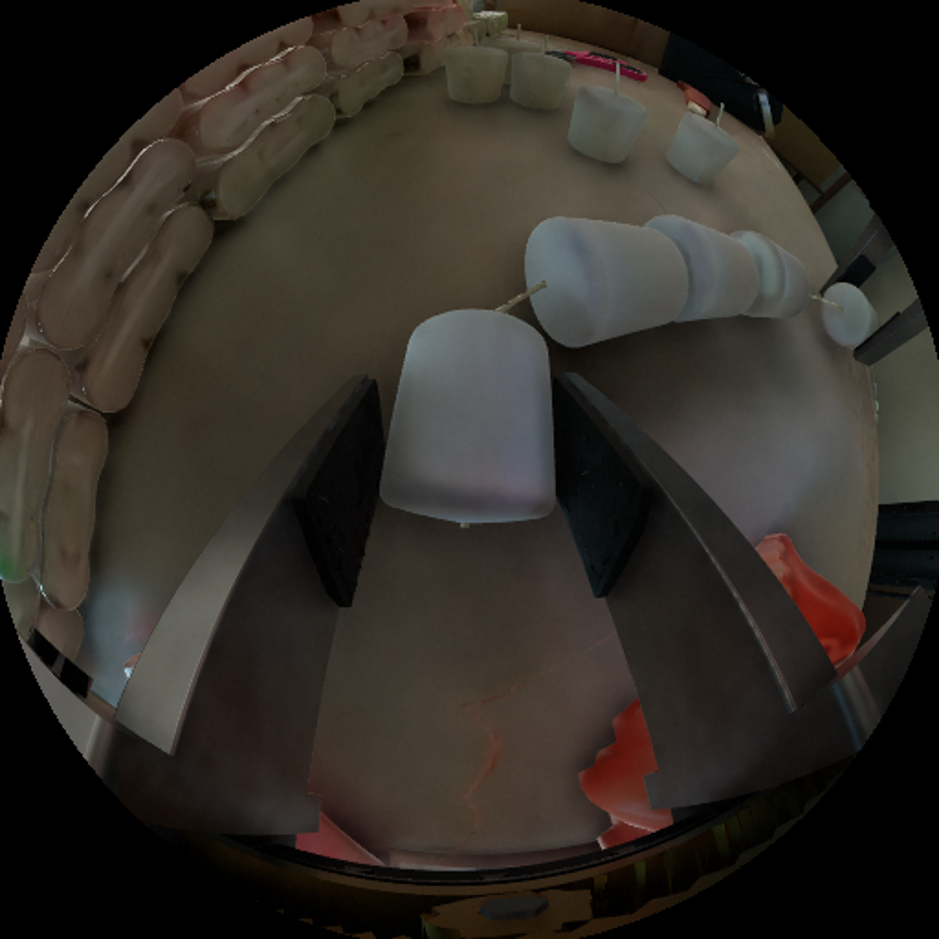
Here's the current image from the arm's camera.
Wider than 3 inches? I mean the white candle at (453, 406). Reply YES or NO.
Answer: NO
